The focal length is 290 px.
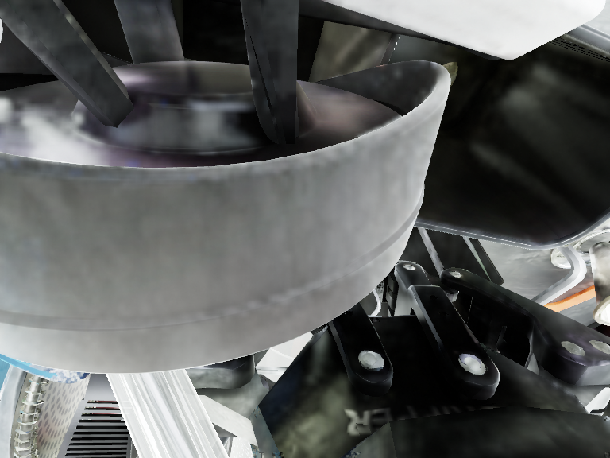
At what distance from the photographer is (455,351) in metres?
0.076

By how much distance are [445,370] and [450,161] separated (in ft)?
0.359

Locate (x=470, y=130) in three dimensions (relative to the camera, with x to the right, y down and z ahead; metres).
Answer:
(0.096, -0.057, 0.168)

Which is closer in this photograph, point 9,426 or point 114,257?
point 114,257

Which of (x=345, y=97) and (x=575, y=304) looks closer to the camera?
(x=345, y=97)

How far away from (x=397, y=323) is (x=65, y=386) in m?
0.150

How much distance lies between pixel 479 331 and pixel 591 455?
0.099m

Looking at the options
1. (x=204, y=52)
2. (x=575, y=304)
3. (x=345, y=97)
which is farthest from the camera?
(x=575, y=304)

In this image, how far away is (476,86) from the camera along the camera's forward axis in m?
0.165

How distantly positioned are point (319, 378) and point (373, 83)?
72mm

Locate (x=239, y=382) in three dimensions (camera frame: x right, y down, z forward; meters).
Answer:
(-0.017, 0.041, 0.077)

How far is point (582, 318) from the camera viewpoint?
0.507 metres

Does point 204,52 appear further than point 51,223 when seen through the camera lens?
Yes

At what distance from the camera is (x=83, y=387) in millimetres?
153

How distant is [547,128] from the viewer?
0.408ft

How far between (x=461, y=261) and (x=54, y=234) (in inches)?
7.40

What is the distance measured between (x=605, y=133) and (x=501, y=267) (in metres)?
0.338

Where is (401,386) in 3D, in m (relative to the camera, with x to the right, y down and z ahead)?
(0.024, 0.039, 0.072)

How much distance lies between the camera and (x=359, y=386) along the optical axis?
0.227 feet

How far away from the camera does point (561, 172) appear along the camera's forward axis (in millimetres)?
116

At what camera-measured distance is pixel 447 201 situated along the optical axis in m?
0.114

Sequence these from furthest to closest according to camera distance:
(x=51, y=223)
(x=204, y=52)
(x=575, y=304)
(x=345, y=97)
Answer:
(x=575, y=304)
(x=204, y=52)
(x=345, y=97)
(x=51, y=223)

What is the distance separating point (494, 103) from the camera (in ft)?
0.510
